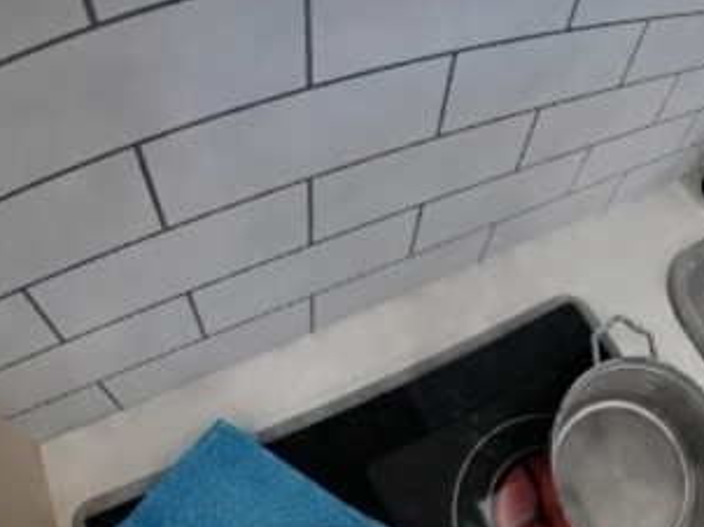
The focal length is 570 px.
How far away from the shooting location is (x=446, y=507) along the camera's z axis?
224 mm

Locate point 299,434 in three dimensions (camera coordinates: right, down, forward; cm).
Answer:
(-2.3, 7.5, 23.9)

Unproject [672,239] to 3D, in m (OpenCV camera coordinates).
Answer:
(0.204, -0.019, 0.322)

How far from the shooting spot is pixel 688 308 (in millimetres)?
286

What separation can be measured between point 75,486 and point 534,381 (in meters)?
0.221

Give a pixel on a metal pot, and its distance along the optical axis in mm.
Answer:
[679, 455], 238 mm

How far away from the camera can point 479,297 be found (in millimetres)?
289

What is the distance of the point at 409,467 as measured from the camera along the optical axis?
0.767 ft

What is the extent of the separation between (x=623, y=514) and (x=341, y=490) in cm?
13.2

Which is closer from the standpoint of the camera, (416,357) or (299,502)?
(299,502)

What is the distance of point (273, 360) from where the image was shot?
10.37 inches

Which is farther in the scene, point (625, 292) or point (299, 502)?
point (625, 292)

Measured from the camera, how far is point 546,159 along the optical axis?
24.6cm

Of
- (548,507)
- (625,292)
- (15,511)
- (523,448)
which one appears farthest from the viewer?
(625,292)

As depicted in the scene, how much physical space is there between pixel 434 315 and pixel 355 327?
41 mm

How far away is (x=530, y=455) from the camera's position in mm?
239

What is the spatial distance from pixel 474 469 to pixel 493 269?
0.111m

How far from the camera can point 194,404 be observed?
0.248m
